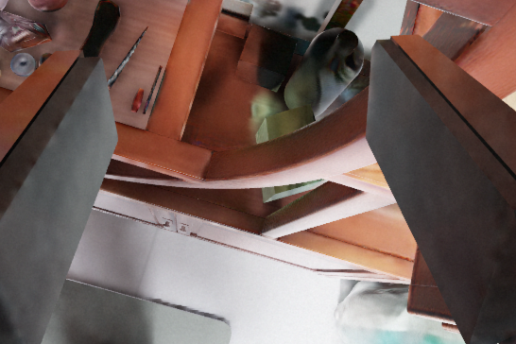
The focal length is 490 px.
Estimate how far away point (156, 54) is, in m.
0.486
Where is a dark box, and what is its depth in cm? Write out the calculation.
Location: (259, 63)
Endpoints: (256, 84), (275, 32)
Apparent span = √((275 - 256)² + (84 - 32)²) = 55 px
Actual span ≈ 9.4 cm
Distance from the camera = focal length · actual span / apparent span = 490 · 9.4 / 55 = 83.7 cm
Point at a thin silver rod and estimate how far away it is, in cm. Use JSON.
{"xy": [110, 86], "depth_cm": 46.9}
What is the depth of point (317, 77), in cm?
68.1
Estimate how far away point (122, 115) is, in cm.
47.1
